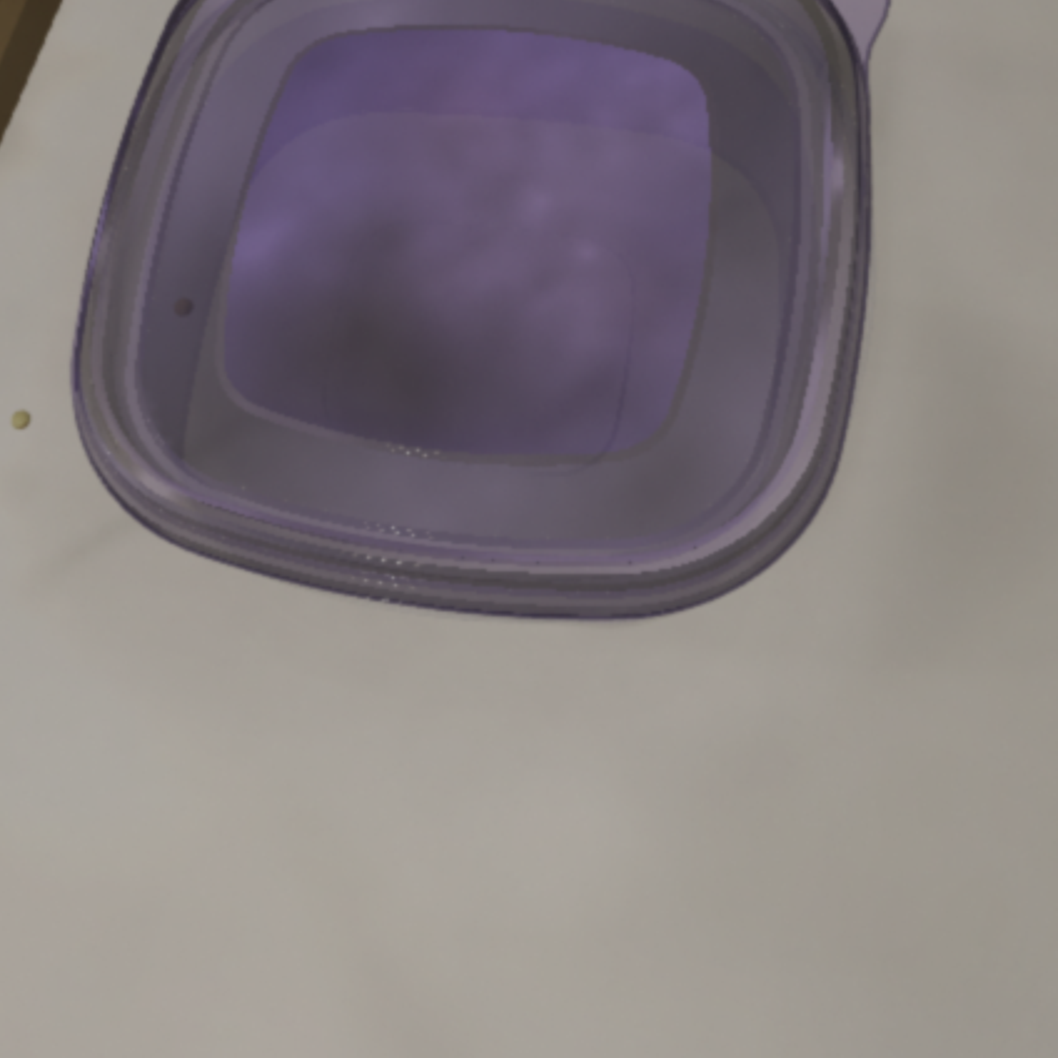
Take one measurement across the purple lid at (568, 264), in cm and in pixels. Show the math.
Real span: about 16.3 cm
Opposite edges: (102, 202), (865, 305)
Apparent span = sqrt((865 - 102)^2 + (305 - 202)^2) = 770 px
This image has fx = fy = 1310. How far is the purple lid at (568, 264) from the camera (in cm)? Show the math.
Distance = focal length * real span / apparent span = 1310 * 16.3 / 770 = 27.7 cm
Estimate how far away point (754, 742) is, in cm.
30.2
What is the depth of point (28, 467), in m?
0.352
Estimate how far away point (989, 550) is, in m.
0.310
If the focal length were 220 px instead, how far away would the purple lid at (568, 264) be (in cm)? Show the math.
Distance = focal length * real span / apparent span = 220 * 16.3 / 770 = 4.7 cm
